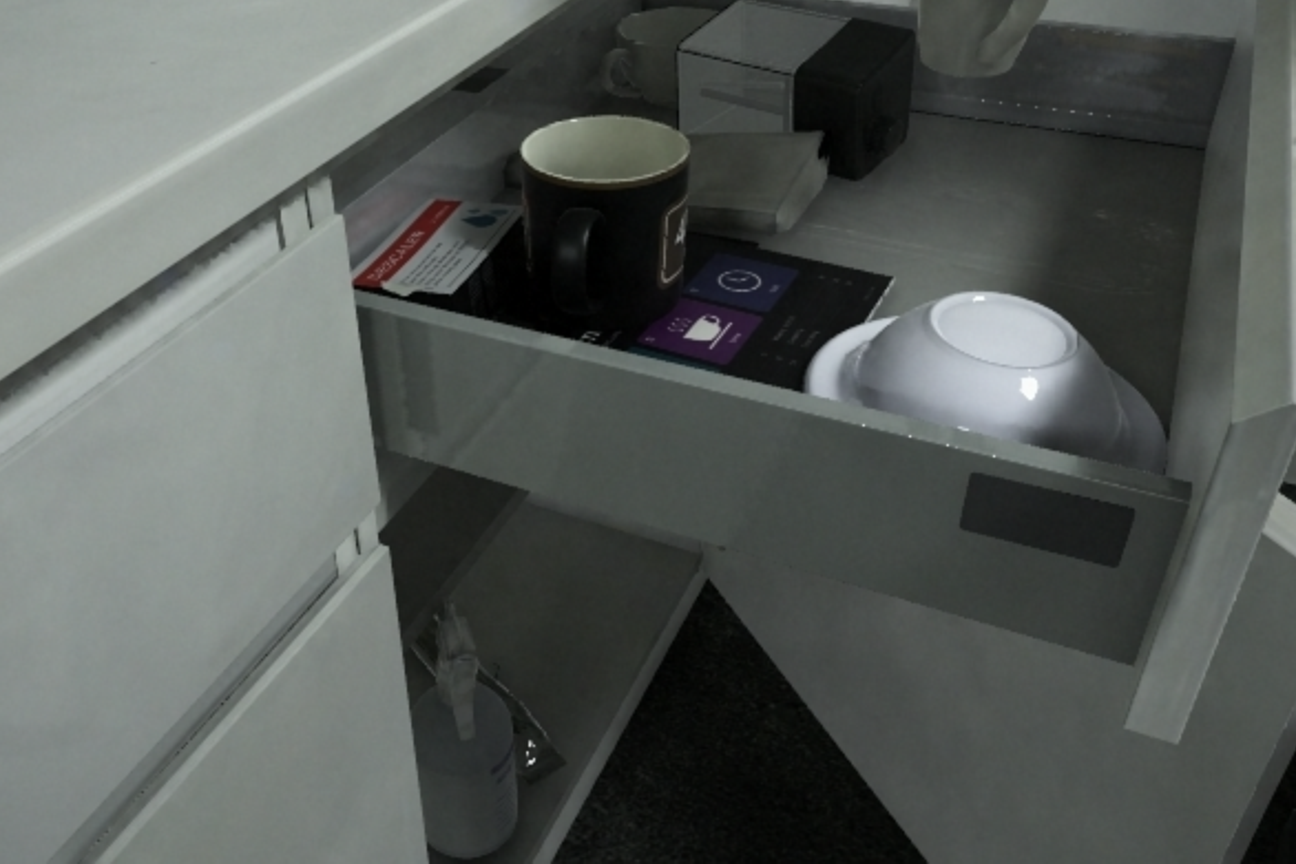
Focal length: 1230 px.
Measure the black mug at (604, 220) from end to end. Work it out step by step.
Physical span: about 12.6 cm
Endpoints: (604, 115), (604, 331)
Apparent span = 331 - 115 = 216 px
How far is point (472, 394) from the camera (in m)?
0.59
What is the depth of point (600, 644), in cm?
122.7
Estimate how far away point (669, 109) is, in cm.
95.8
